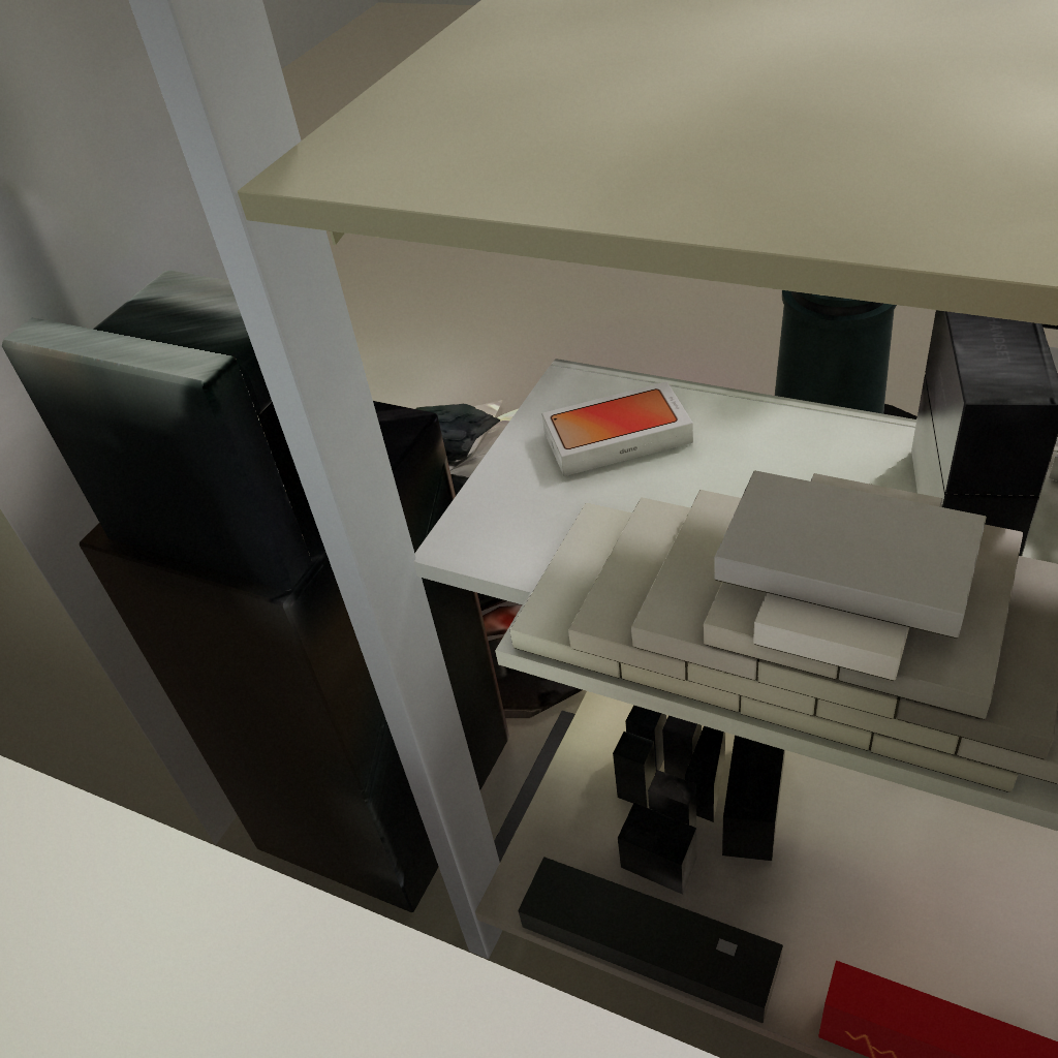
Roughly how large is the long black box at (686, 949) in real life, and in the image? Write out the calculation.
Actual span ≈ 33.1 cm
Edges: (529, 886), (773, 984)
Span in pixels = sqrt((773 - 529)^2 + (984 - 886)^2) = 263 px
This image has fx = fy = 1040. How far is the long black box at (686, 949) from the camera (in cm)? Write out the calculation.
Depth = focal length * actual span / span in pixels = 1040 * 33.1 / 263 = 130.9 cm
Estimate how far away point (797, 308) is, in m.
1.444
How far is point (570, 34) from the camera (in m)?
0.846
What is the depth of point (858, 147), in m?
0.646
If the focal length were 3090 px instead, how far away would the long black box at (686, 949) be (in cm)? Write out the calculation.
Depth = focal length * actual span / span in pixels = 3090 * 33.1 / 263 = 388.9 cm
